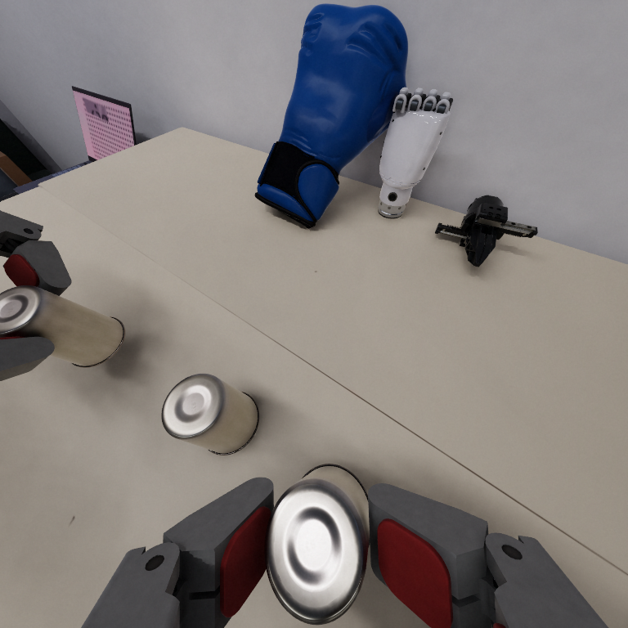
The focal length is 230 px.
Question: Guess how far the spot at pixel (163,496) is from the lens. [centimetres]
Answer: approx. 20.2 cm

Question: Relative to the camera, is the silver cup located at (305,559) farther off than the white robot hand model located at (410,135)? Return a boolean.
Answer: false

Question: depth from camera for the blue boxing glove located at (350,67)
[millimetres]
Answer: approx. 303 mm

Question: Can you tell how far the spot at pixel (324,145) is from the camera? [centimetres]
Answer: approx. 33.9 cm

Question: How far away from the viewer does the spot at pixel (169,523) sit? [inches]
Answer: approx. 7.6 in

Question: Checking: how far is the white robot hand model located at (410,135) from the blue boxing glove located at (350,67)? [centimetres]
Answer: approx. 11.9 cm

